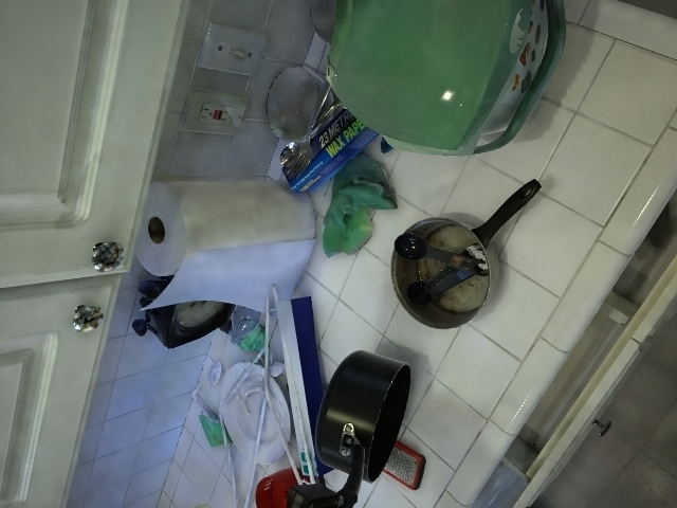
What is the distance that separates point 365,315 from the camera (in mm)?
1006

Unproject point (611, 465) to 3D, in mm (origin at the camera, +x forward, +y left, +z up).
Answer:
(1657, -777, -600)

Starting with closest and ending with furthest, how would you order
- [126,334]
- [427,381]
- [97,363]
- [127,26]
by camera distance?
[127,26]
[97,363]
[427,381]
[126,334]

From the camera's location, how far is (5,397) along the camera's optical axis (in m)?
0.569

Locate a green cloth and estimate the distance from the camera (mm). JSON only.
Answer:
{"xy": [350, 220], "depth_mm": 990}

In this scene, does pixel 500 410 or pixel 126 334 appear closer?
pixel 500 410

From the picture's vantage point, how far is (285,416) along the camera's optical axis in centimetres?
113.5

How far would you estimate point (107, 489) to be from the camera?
132.1 centimetres

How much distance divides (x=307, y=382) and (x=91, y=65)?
0.711 m

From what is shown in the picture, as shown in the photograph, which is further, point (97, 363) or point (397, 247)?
point (397, 247)

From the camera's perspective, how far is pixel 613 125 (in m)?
0.722

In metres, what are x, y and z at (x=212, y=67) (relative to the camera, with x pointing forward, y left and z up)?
(0.896, 0.194, 0.287)

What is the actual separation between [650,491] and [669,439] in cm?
16.4

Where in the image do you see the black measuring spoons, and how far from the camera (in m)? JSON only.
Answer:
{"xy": [460, 262], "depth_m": 0.838}

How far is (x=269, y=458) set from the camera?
117.4 centimetres

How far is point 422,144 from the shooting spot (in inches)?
25.65

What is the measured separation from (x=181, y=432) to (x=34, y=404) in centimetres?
85.2

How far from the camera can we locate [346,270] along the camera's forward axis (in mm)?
1023

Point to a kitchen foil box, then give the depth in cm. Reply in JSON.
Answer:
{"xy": [302, 332], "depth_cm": 104.8}

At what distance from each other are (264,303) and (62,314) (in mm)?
562
